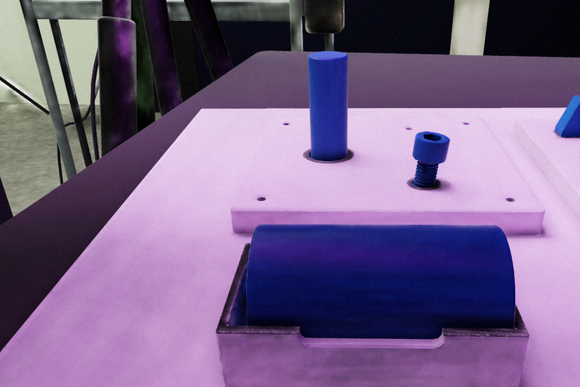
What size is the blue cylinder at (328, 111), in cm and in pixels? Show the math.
Real size ≈ 4.4 cm
Endpoints: (328, 51), (328, 161)
Size in pixels = 161 - 51 = 110 px
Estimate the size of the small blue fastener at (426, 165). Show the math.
Real size ≈ 2.1 cm
Endpoints: (422, 187), (434, 132)
Size in pixels = sqrt((434 - 422)^2 + (187 - 132)^2) = 56 px
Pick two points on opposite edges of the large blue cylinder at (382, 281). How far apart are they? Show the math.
Real size ≈ 5.8 cm
Endpoints: (245, 281), (515, 282)
Size in pixels = sqrt((515 - 245)^2 + (282 - 281)^2) = 270 px
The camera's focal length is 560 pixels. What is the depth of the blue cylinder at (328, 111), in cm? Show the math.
Distance from the camera = focal length * real size / size in pixels = 560 * 4.4 / 110 = 22.4 cm
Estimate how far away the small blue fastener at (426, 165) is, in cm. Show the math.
Distance from the camera = focal length * real size / size in pixels = 560 * 2.1 / 56 = 21.0 cm
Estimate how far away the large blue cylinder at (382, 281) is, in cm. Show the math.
Distance from the camera = focal length * real size / size in pixels = 560 * 5.8 / 270 = 12.0 cm
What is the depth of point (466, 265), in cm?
12.0
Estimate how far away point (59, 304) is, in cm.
16.3
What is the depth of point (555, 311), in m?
0.157
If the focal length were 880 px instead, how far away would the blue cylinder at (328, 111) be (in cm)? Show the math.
Distance from the camera = focal length * real size / size in pixels = 880 * 4.4 / 110 = 35.2 cm
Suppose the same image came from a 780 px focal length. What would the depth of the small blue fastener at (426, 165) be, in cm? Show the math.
Distance from the camera = focal length * real size / size in pixels = 780 * 2.1 / 56 = 29.2 cm
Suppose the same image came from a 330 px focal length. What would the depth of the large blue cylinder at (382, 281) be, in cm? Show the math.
Distance from the camera = focal length * real size / size in pixels = 330 * 5.8 / 270 = 7.1 cm
